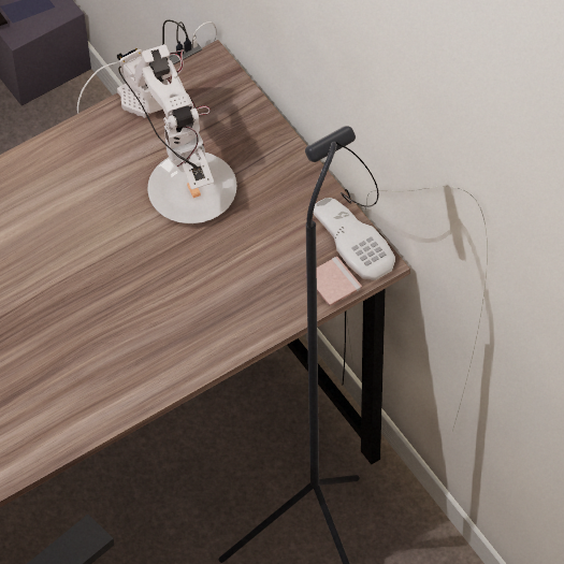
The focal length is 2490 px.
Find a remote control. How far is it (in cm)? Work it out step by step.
Location: (358, 249)
Edge pixels: (338, 252), (366, 224)
Size in the image = √((366 − 338)² + (252 − 224)²) = 40 px
Real size ≈ 8.0 cm
Depth = focal length × real size / size in the image = 2490 × 8.0 / 40 = 498.0 cm
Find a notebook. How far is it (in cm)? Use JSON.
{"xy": [330, 288], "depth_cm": 474.1}
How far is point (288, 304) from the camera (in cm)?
473.2
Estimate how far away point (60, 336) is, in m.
4.698
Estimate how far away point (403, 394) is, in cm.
520.3
